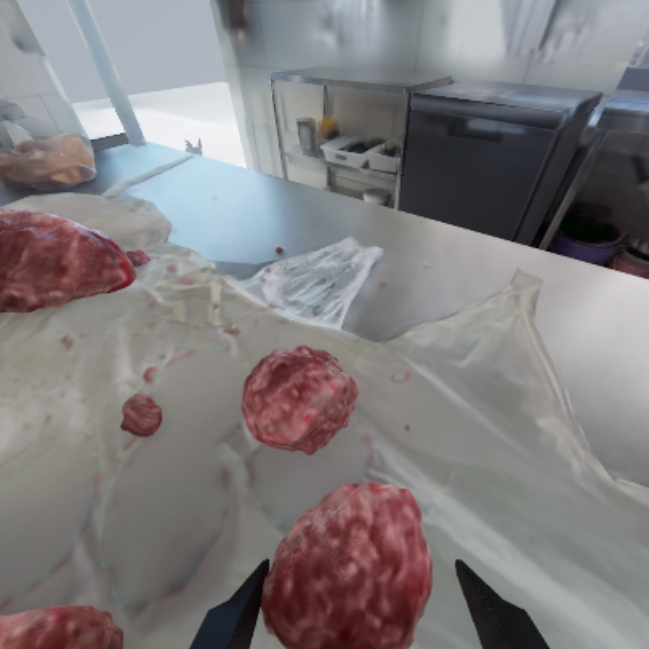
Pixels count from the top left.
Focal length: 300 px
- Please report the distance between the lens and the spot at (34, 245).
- It's roughly 32.5 centimeters from the lens.
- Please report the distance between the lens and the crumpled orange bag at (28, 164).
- It's roughly 58.0 centimeters from the lens.
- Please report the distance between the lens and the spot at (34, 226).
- It's roughly 34.9 centimeters from the lens.
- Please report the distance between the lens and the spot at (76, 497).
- It's roughly 19.6 centimeters from the lens.
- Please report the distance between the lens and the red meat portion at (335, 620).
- It's roughly 10.7 centimeters from the lens.
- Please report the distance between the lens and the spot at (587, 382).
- It's roughly 23.0 centimeters from the lens.
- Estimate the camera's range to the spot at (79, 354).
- Maybe 28.4 centimeters.
